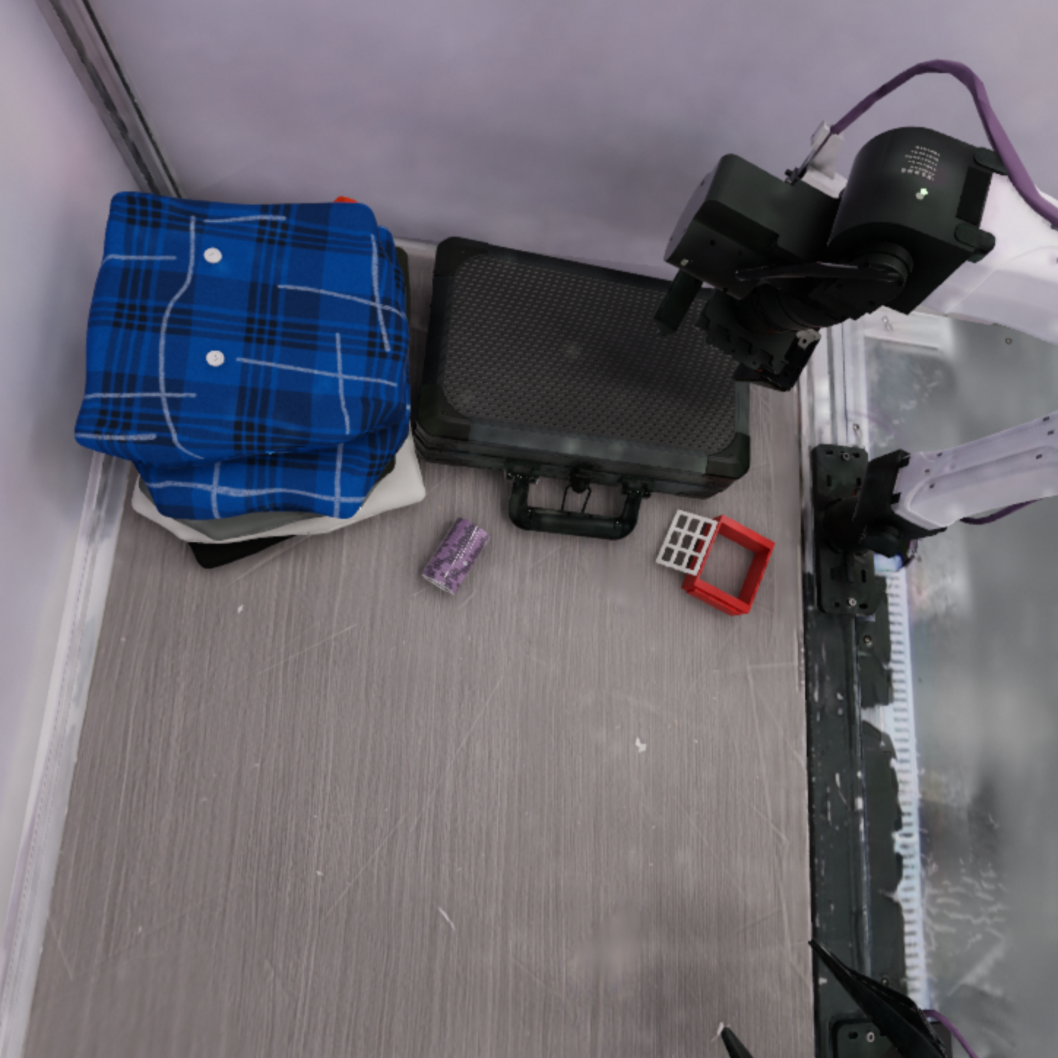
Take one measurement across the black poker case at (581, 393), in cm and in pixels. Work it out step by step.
Real span ≈ 33.0 cm
Opposite edges: (422, 375), (749, 414)
Apparent span = √((749 - 422)² + (414 - 375)²) = 329 px
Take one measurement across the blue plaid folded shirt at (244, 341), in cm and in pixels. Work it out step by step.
Real span ≈ 21.0 cm
Opposite edges: (239, 457), (251, 204)
Apparent span = √((251 - 239)² + (457 - 204)²) = 253 px
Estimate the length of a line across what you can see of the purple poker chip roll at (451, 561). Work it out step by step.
Real span ≈ 7.0 cm
Opposite edges: (437, 585), (474, 524)
Apparent span = √((474 - 437)² + (585 - 524)²) = 71 px
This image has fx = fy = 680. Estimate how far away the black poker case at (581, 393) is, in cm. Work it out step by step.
Distance from the camera = focal length × real span / apparent span = 680 × 33.0 / 329 = 68.2 cm
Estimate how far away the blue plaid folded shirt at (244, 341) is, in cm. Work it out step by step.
Distance from the camera = focal length × real span / apparent span = 680 × 21.0 / 253 = 56.4 cm
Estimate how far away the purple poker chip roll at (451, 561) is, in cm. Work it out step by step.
Distance from the camera = focal length × real span / apparent span = 680 × 7.0 / 71 = 67.0 cm
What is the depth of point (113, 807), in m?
0.589
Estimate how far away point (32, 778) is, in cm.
58.9
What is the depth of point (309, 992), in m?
0.595
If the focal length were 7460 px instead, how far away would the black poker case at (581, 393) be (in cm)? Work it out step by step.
Distance from the camera = focal length × real span / apparent span = 7460 × 33.0 / 329 = 748.3 cm
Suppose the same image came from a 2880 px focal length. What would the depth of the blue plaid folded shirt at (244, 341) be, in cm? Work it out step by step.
Distance from the camera = focal length × real span / apparent span = 2880 × 21.0 / 253 = 239.1 cm
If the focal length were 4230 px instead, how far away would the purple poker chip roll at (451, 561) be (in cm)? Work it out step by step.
Distance from the camera = focal length × real span / apparent span = 4230 × 7.0 / 71 = 417.0 cm
